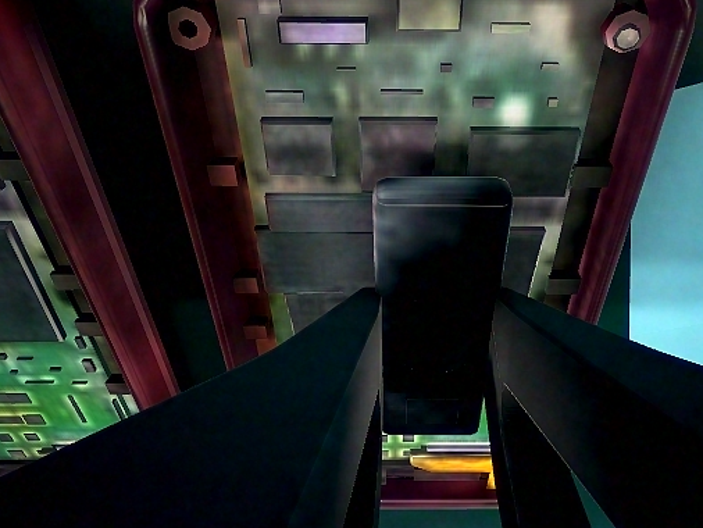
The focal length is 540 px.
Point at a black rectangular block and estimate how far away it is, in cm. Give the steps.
Position in the image: (435, 291)
Edges: (382, 305), (494, 305)
Apparent size = 494 - 382 = 112 px
Physical size ≈ 1.4 cm
Depth = focal length × physical size / apparent size = 540 × 1.4 / 112 = 6.8 cm
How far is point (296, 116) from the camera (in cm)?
6.5
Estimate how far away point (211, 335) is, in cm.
10.3
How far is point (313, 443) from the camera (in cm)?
2.6
